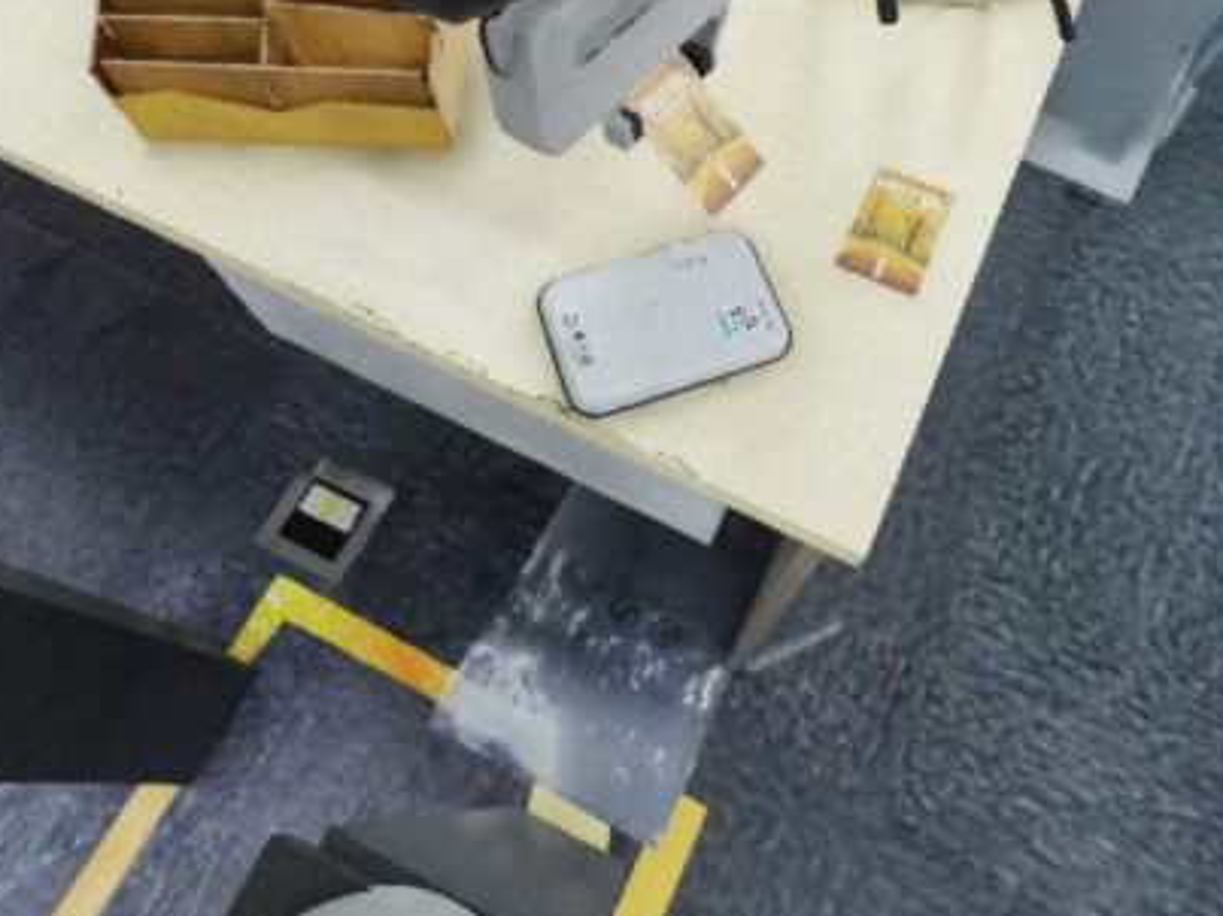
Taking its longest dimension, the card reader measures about 131 millimeters.
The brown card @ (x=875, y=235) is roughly 54 millimeters across.
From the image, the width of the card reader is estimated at 89 millimeters.
